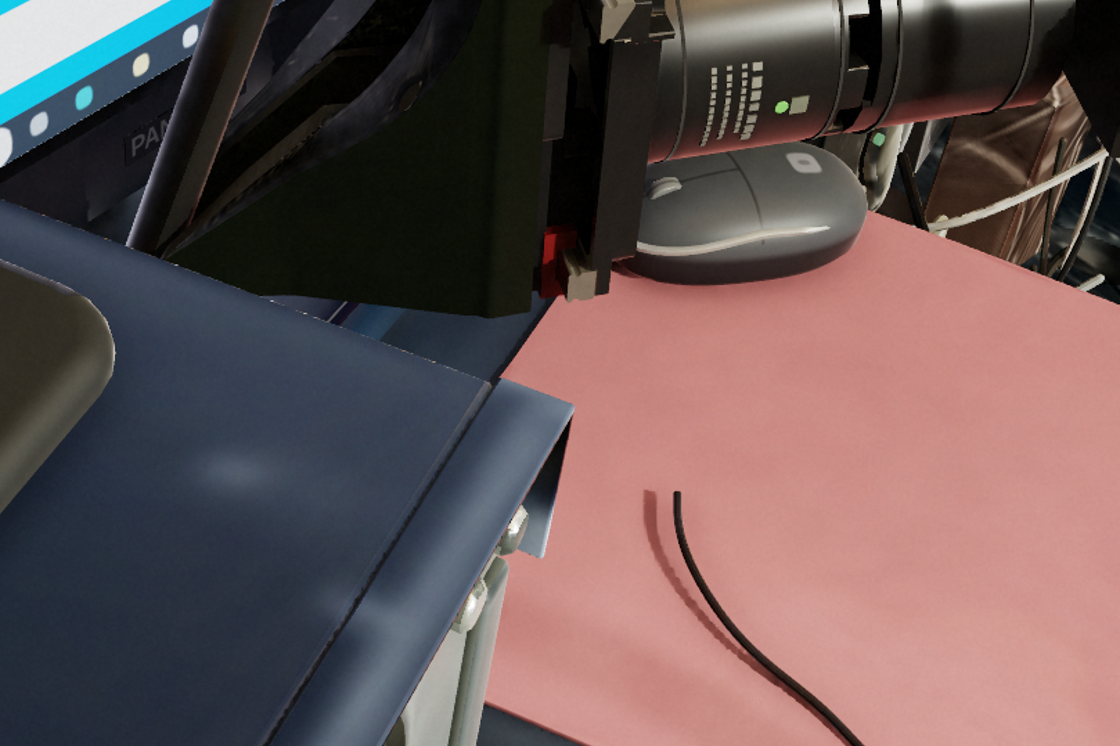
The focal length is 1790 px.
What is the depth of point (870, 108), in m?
0.403
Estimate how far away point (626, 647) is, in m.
0.499
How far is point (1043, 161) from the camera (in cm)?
87.0
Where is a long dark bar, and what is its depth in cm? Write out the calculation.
Position in the image: (186, 146)
Edge pixels: (206, 18), (260, 38)
Size in pixels = √((260 - 206)² + (38 - 18)²) = 58 px
Real size ≈ 1.2 cm
Depth = focal length × real size / size in pixels = 1790 × 1.2 / 58 = 37.0 cm
